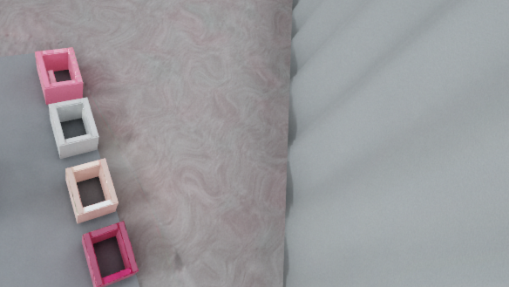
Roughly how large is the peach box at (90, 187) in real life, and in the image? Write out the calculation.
True size ≈ 7.4 cm
Edges: (84, 163), (98, 217)
Size in pixels = √((98 - 84)² + (217 - 163)²) = 56 px
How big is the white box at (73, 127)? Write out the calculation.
True size ≈ 7.6 cm
Edges: (67, 100), (80, 153)
Size in pixels = √((80 - 67)² + (153 - 100)²) = 55 px
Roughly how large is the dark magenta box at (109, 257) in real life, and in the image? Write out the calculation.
True size ≈ 6.5 cm
Edges: (101, 228), (117, 281)
Size in pixels = √((117 - 101)² + (281 - 228)²) = 55 px
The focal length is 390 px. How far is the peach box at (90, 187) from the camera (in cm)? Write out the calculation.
Distance from the camera = focal length × true size / size in pixels = 390 × 7.4 / 56 = 51.5 cm
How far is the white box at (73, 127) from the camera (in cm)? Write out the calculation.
Distance from the camera = focal length × true size / size in pixels = 390 × 7.6 / 55 = 53.9 cm
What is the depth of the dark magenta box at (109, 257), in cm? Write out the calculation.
Distance from the camera = focal length × true size / size in pixels = 390 × 6.5 / 55 = 46.1 cm
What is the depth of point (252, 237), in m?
0.597
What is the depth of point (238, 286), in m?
0.556
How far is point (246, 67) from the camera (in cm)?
74.6
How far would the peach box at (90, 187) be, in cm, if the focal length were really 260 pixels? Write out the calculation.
Distance from the camera = focal length × true size / size in pixels = 260 × 7.4 / 56 = 34.4 cm
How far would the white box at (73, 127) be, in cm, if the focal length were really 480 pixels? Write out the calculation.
Distance from the camera = focal length × true size / size in pixels = 480 × 7.6 / 55 = 66.3 cm
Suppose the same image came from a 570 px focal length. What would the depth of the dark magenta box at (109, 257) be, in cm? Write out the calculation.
Distance from the camera = focal length × true size / size in pixels = 570 × 6.5 / 55 = 67.4 cm
